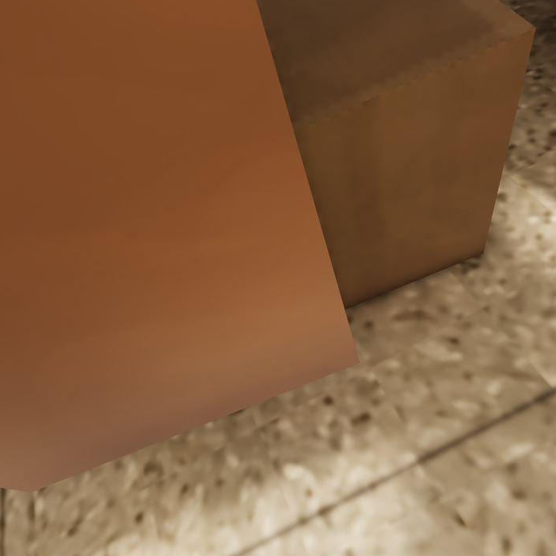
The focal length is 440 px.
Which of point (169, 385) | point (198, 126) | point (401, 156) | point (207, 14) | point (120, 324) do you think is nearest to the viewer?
point (207, 14)

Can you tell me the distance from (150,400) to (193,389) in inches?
1.25

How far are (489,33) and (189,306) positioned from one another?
215 millimetres

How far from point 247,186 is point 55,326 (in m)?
0.12

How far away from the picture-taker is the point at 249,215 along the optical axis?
198 mm

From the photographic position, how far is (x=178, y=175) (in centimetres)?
17.0

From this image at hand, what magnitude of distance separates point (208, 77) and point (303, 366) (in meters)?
0.25

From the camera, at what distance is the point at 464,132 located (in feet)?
0.89

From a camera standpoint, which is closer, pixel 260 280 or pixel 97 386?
pixel 260 280

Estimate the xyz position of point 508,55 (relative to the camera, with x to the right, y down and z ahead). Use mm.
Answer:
(122, -118, 237)

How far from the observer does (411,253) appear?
1.190 feet

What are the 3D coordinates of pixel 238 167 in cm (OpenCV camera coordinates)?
(-1.6, -4.4, 17.5)

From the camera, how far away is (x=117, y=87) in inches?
5.41

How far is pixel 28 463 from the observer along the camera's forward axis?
343 mm

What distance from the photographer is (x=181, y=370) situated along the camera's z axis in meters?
0.29

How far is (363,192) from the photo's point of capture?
28.8 cm

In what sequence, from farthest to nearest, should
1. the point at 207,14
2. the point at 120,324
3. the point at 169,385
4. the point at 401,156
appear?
the point at 169,385 > the point at 401,156 > the point at 120,324 > the point at 207,14

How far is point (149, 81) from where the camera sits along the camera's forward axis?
0.14 m

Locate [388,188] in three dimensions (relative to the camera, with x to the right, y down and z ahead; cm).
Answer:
(7.3, -5.9, 29.3)

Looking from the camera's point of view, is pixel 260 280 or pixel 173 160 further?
pixel 260 280

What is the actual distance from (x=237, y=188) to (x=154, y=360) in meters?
0.14

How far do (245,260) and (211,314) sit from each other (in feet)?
0.15

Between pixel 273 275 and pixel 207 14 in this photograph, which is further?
pixel 273 275
